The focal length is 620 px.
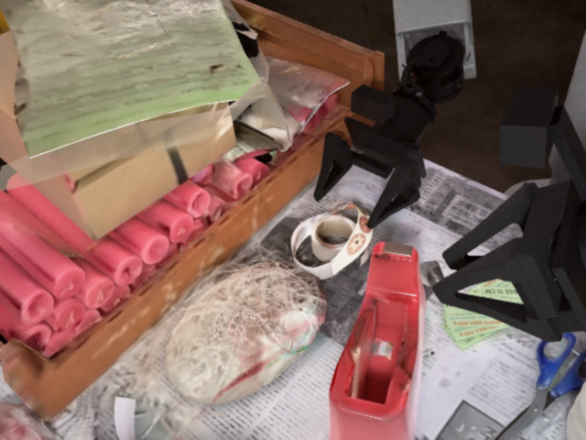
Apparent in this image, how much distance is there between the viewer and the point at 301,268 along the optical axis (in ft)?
2.294

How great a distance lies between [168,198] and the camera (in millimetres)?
706

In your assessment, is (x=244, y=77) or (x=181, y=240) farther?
(x=181, y=240)

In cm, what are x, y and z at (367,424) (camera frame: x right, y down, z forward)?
(6.0, 16.5, 50.3)

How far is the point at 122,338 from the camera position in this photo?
25.79 inches

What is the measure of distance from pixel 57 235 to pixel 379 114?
0.374m

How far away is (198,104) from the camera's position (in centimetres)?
57.5

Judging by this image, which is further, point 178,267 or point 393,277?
point 178,267

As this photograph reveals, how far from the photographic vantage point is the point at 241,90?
592 millimetres

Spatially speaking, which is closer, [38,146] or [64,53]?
[38,146]

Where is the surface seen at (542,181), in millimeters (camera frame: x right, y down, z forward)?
(528, -82, 1321)

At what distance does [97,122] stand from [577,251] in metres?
0.415

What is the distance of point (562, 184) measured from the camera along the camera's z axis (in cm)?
37.5

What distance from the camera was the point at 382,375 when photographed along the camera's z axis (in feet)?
2.002

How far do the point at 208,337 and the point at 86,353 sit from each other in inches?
4.79

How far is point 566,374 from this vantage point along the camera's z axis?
0.605 meters

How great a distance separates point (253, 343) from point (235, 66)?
0.275 meters
